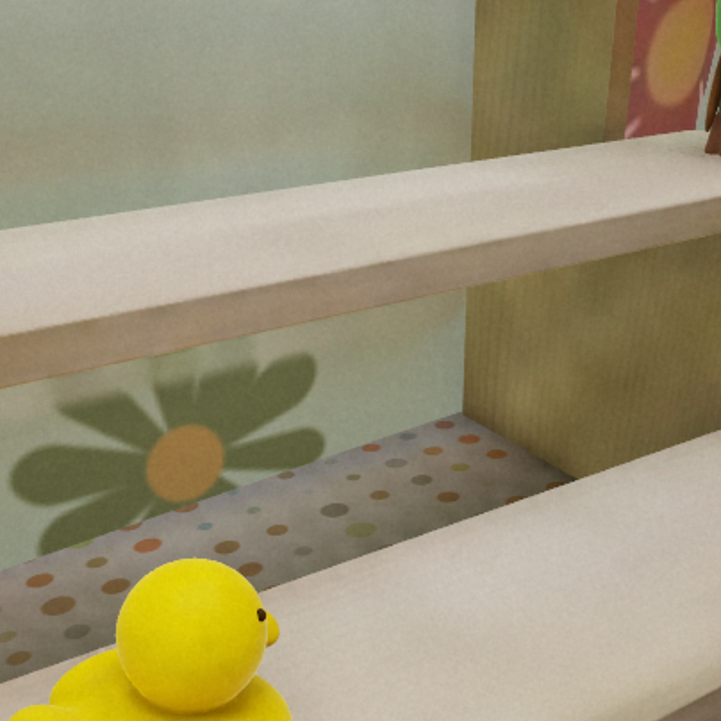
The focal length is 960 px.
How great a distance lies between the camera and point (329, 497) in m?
0.32

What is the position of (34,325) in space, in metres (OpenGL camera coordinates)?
(-0.049, 0.005, -0.145)

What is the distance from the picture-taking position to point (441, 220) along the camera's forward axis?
0.20 metres

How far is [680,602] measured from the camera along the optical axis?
17.5cm

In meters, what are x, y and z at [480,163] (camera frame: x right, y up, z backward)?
(0.031, 0.050, -0.258)

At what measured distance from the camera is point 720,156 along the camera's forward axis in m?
0.26

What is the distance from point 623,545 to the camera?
0.19 m

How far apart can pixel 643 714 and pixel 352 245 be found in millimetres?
97

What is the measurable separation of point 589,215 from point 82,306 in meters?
0.10

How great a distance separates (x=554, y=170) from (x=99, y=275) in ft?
0.41

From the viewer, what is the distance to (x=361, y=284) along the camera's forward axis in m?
0.17

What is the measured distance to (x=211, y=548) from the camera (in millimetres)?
290

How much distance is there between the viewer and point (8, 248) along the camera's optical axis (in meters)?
0.19

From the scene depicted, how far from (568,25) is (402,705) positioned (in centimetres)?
21.5

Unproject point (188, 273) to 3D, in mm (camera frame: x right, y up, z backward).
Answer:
(-30, 15, -169)

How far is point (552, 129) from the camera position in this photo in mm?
306
